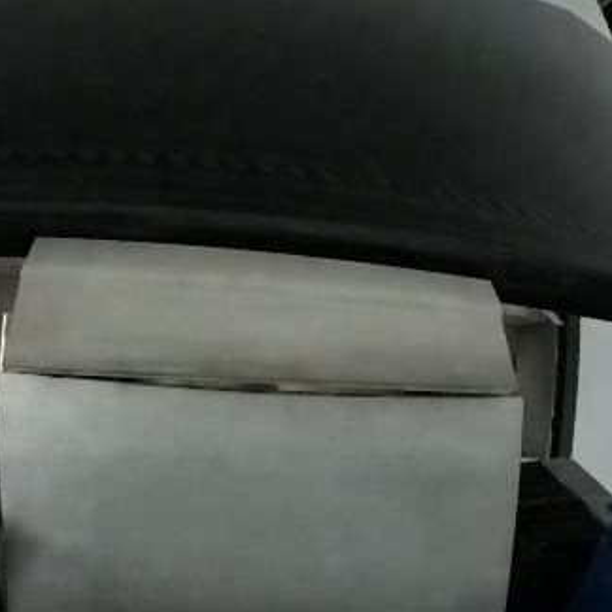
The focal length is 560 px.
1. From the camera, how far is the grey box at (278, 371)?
around 41 millimetres
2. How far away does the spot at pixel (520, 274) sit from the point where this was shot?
around 51 millimetres
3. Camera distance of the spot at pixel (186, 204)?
around 44 millimetres
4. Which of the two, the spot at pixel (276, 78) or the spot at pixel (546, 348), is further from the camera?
the spot at pixel (546, 348)
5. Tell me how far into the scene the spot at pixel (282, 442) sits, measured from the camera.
around 43 millimetres
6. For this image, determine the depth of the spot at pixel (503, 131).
around 71 millimetres
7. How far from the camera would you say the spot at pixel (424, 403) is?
around 45 millimetres
